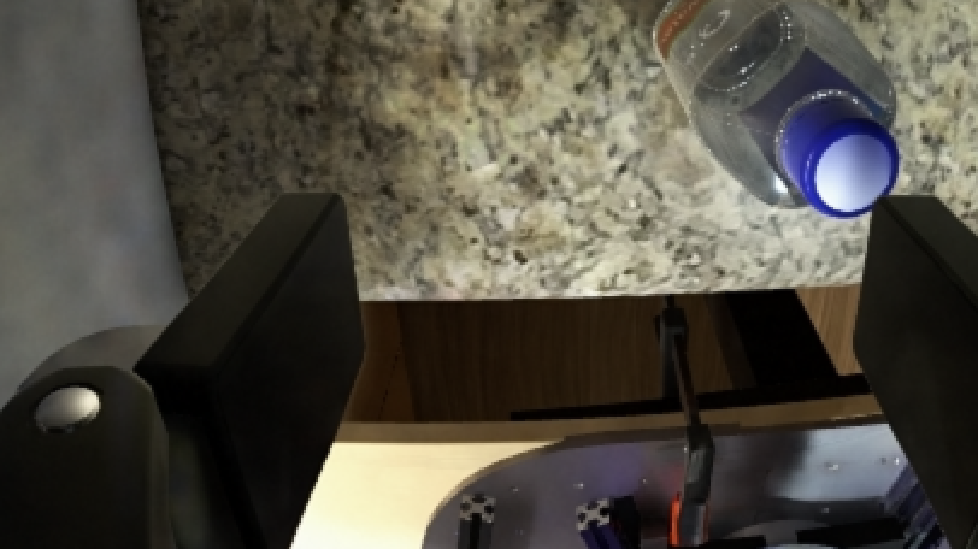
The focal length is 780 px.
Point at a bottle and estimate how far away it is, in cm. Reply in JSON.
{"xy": [733, 66], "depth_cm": 24.2}
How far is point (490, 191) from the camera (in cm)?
40.1
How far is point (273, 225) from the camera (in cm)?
7.2
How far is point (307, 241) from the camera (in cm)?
7.0
